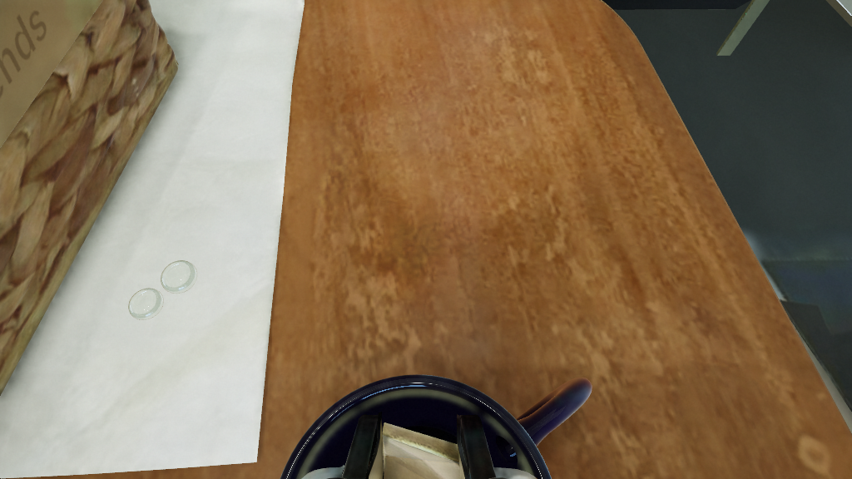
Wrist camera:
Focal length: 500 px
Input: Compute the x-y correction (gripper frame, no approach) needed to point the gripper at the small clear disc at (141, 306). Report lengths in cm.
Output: Shift 14.5 centimeters to the left and 1.8 centimeters up.
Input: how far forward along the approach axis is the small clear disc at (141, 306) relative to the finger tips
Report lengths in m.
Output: Still 0.099 meters.
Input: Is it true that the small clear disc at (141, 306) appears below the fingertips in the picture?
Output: No.
